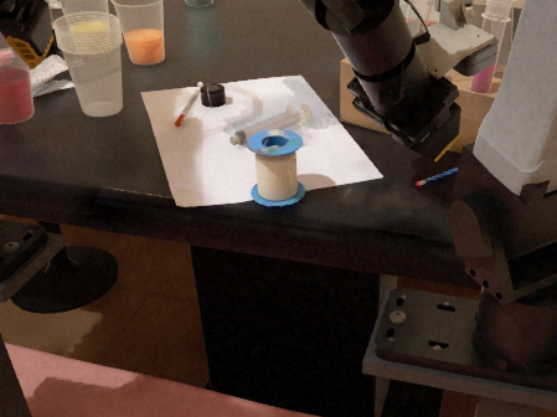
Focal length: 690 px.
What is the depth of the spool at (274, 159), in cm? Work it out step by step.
Actual size ≈ 7.8 cm
Endpoints: (273, 129), (277, 207)
Size in pixels = √((277 − 273)² + (207 − 129)²) = 78 px
Distance from the camera = focal length × actual size / size in pixels = 690 × 7.8 / 78 = 69.0 cm
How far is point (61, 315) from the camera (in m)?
1.615
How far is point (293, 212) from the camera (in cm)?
66.8
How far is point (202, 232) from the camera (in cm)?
68.2
